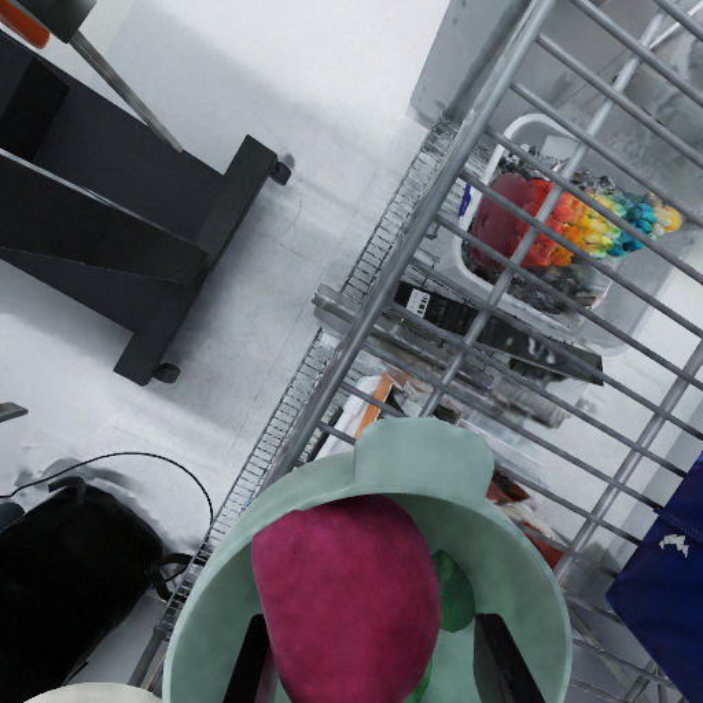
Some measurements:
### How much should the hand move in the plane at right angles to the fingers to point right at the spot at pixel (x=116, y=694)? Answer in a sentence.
Aligning the claw with the spot at pixel (x=116, y=694) in the gripper's frame takes 106 mm to the left and 63 mm down.

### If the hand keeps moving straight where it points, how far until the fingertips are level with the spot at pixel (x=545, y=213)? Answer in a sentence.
The along-axis distance from the fingertips to the spot at pixel (x=545, y=213) works out to 53 mm.

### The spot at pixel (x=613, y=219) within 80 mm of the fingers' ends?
nope

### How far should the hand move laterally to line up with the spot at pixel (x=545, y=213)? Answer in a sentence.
The sideways correction needed to align the end effector with the spot at pixel (x=545, y=213) is 76 mm to the right.

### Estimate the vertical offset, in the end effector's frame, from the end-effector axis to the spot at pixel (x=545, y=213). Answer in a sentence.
In the wrist view, the vertical jog that puts the tool tip in line with the spot at pixel (x=545, y=213) is 140 mm up.

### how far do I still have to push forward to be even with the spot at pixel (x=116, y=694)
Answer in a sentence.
Ignoring sideways offset, the spot at pixel (x=116, y=694) is ahead of the fingertips along the gripper's pointing direction by 31 mm.

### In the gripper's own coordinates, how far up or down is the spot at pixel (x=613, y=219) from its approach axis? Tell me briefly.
Shift 137 mm up.

